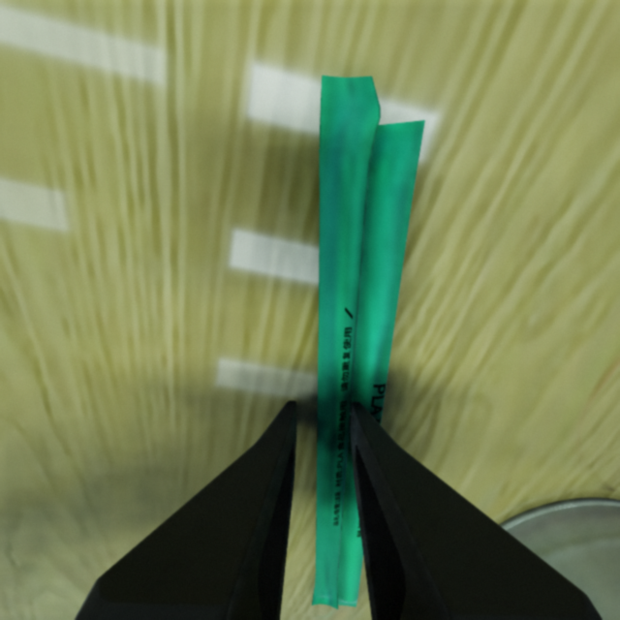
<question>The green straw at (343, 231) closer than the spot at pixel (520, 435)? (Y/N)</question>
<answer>Y.</answer>
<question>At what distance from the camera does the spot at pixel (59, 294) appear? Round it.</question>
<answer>Approximately 9 cm.</answer>
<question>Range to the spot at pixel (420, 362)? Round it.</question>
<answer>Approximately 11 cm.</answer>
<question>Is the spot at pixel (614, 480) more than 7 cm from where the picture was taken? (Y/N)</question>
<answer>Y.</answer>
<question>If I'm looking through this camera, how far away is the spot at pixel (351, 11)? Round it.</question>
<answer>Approximately 7 cm.</answer>
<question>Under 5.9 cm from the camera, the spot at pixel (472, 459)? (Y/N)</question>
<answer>N.</answer>
